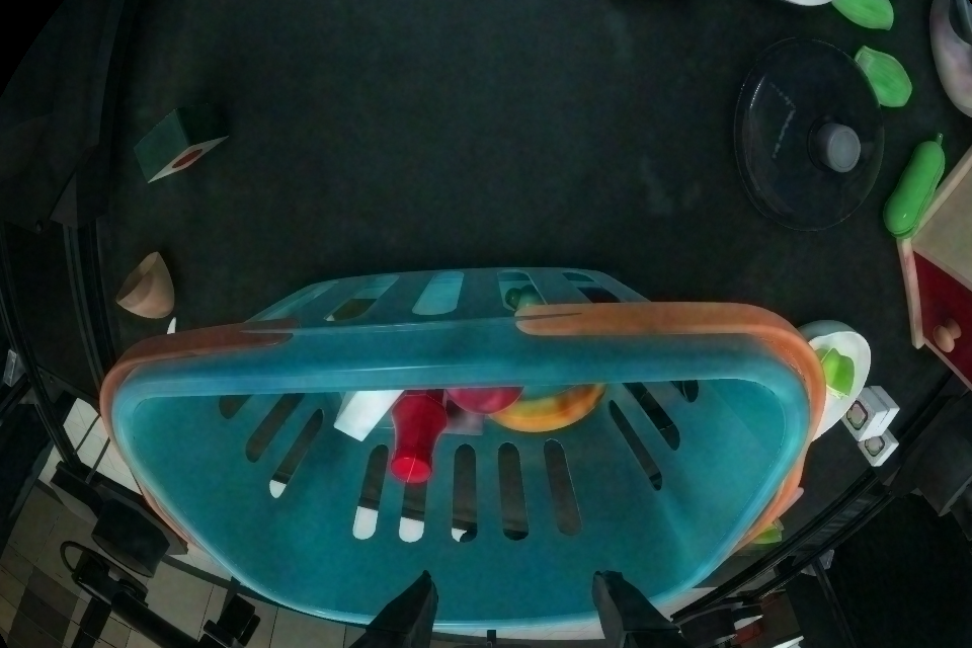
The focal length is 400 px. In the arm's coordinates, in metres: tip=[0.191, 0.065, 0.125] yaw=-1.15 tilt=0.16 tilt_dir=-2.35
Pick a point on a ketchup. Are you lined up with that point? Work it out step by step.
Ketchup: pixel (420, 428)
Going straight down, the gripper lands at: (501, 354)
Gap right in the image ≈ -0.041 m
Gap up in the image ≈ -0.025 m
Image right, in the arm's axes = (cos(yaw), sin(yaw)) = (cos(-1.15), sin(-1.15)) = (0.408, -0.913)
Image up, in the arm's axes = (-sin(yaw), cos(yaw)) = (0.913, 0.408)
Move = gap right × image right + gap up × image up = -0.041 × (0.408, -0.913) + (-0.025) × (0.913, 0.408) = (-0.040, 0.027) m
Target = tip + move = (0.191, 0.065) + (-0.040, 0.027) = (0.151, 0.092) m
Distance to move = √((-0.040)² + 0.027²) = 0.048 m
Lined up (within 0.02 m)? 0.048 ≥ 0.02, so no
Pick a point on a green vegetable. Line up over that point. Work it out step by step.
Green vegetable: pixel (912, 197)
Going straight down, the gripper lands at: (501, 354)
Gap right in the image ≈ 0.268 m
Gap up in the image ≈ 0.108 m
Image right, in the arm's axes = (cos(yaw), sin(yaw)) = (cos(-1.15), sin(-1.15)) = (0.408, -0.913)
Image up, in the arm's axes = (-sin(yaw), cos(yaw)) = (0.913, 0.408)
Move = gap right × image right + gap up × image up = 0.268 × (0.408, -0.913) + 0.108 × (0.913, 0.408) = (0.208, -0.201) m
Target = tip + move = (0.191, 0.065) + (0.208, -0.201) = (0.399, -0.136) m
Distance to move = √(0.208² + (-0.201)²) = 0.289 m
Lined up before the move (within 0.02 m)? 0.289 ≥ 0.02, so no
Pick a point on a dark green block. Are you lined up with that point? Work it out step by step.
Dark green block: pixel (173, 143)
Going straight down, the gripper lands at: (501, 354)
Gap right in the image ≈ -0.145 m
Gap up in the image ≈ 0.125 m
Image right, in the arm's axes = (cos(yaw), sin(yaw)) = (cos(-1.15), sin(-1.15)) = (0.408, -0.913)
Image up, in the arm's axes = (-sin(yaw), cos(yaw)) = (0.913, 0.408)
Move = gap right × image right + gap up × image up = -0.145 × (0.408, -0.913) + 0.125 × (0.913, 0.408) = (0.055, 0.183) m
Target = tip + move = (0.191, 0.065) + (0.055, 0.183) = (0.246, 0.248) m
Distance to move = √(0.055² + 0.183²) = 0.191 m
Lined up (within 0.02 m)? 0.191 ≥ 0.02, so no
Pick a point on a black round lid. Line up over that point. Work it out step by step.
Black round lid: pixel (783, 118)
Going straight down, the gripper lands at: (501, 354)
Gap right in the image ≈ 0.141 m
Gap up in the image ≈ 0.125 m
Image right, in the arm's axes = (cos(yaw), sin(yaw)) = (cos(-1.15), sin(-1.15)) = (0.408, -0.913)
Image up, in the arm's axes = (-sin(yaw), cos(yaw)) = (0.913, 0.408)
Move = gap right × image right + gap up × image up = 0.141 × (0.408, -0.913) + 0.125 × (0.913, 0.408) = (0.172, -0.078) m
Target = tip + move = (0.191, 0.065) + (0.172, -0.078) = (0.363, -0.013) m
Distance to move = √(0.172² + (-0.078)²) = 0.189 m
Lined up before the move (within 0.02 m)? 0.189 ≥ 0.02, so no
